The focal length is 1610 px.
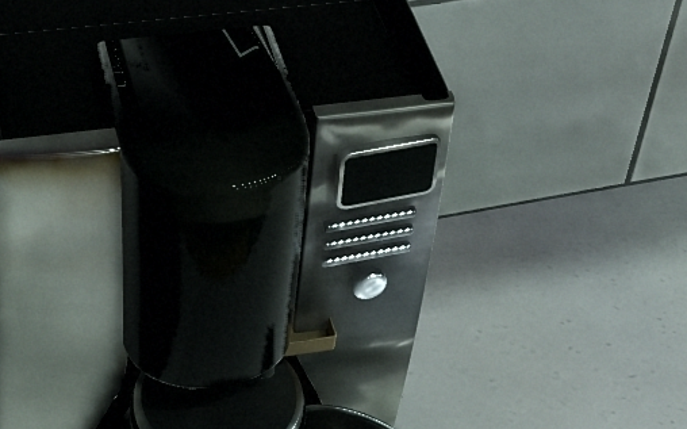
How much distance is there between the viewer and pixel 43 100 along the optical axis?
0.691m

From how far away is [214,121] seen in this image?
683 millimetres

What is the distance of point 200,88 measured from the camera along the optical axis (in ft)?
2.287

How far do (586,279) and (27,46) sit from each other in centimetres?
54.3

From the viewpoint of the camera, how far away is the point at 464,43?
105.8cm

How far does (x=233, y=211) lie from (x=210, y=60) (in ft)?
0.275

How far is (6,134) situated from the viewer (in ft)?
2.209

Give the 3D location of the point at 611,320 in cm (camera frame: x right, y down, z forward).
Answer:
(18.4, 7.2, 111.9)

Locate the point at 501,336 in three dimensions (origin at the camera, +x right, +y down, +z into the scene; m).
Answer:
(0.106, 0.082, 1.099)

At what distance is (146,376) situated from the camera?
777 millimetres

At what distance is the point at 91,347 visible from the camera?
2.454 ft

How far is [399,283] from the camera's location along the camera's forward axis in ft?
2.563

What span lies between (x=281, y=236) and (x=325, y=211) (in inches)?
1.98

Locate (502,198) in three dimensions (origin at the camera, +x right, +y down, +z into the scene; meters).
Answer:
(0.115, -0.012, 1.179)

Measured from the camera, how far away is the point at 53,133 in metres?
0.676
